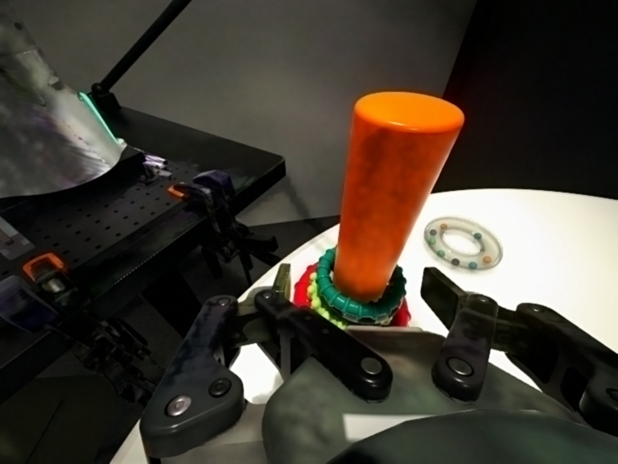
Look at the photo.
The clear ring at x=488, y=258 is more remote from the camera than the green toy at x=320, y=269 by 86 mm.
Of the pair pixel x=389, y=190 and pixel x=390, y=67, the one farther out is pixel x=390, y=67.
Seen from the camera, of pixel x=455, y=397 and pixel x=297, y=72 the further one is pixel x=297, y=72.
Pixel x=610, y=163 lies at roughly 840 mm from the camera.
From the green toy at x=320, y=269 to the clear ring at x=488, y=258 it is 202 mm.
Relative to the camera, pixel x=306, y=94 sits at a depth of 1293 mm.
